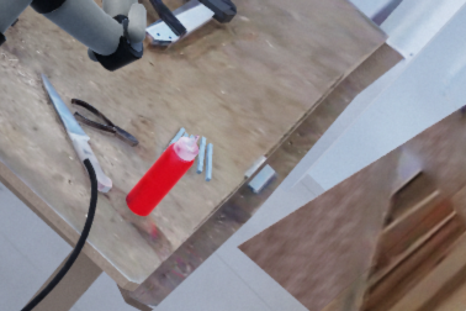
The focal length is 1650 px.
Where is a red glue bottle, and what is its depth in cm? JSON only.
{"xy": [160, 180], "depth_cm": 310.9}
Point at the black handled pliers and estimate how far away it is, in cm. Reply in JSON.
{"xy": [120, 132], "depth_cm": 328.8}
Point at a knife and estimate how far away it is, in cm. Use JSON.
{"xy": [77, 133], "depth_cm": 320.8}
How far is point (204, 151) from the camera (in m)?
3.422
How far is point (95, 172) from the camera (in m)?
3.149
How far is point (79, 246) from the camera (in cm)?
301.0
